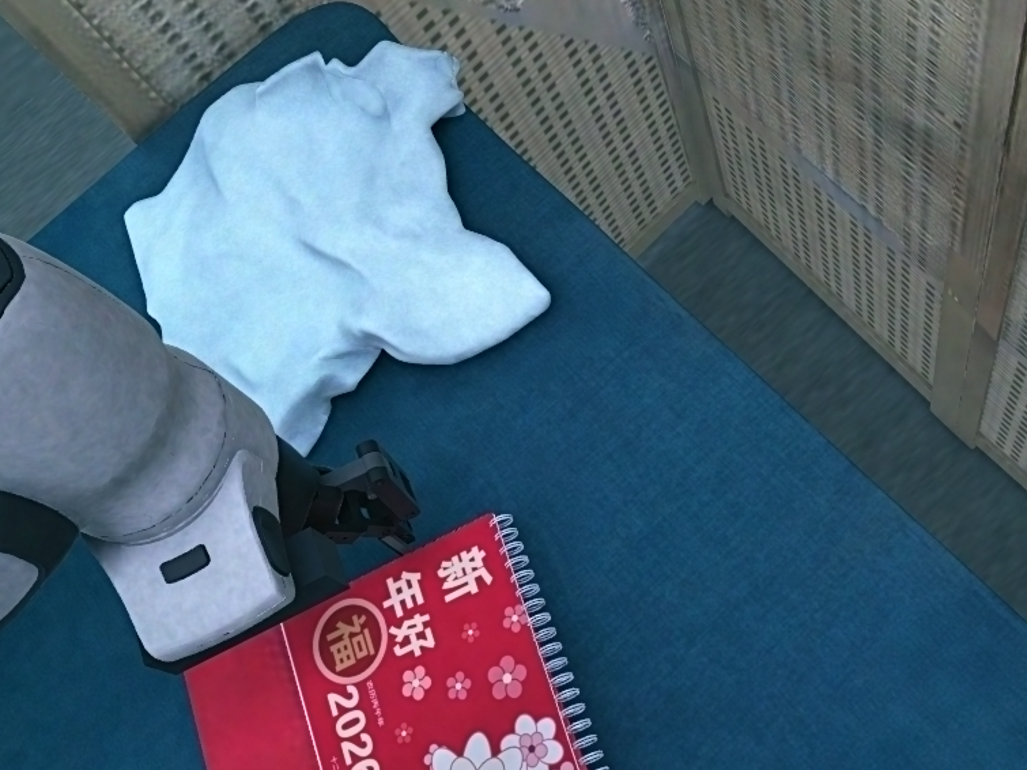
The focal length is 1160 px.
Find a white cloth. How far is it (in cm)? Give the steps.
Location: (309, 158)
Edge pixels: (162, 335), (445, 169)
Size in pixels = sqrt((445 - 162)^2 + (335 - 169)^2) = 328 px
Physical size: about 23.4 cm
Depth = focal length * physical size / size in pixels = 1160 * 23.4 / 328 = 82.8 cm
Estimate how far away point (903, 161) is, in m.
1.065
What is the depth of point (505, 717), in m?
0.641
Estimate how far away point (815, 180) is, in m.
1.282
